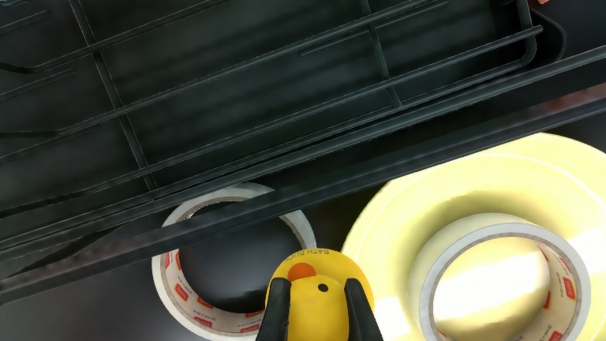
1. Left or right of the claw is the white tape roll located at (560, 305)?
Right.
2. How far forward is the white tape roll located at (560, 305), measured from the fingertips along where the gripper points in cm?
2.8 cm.
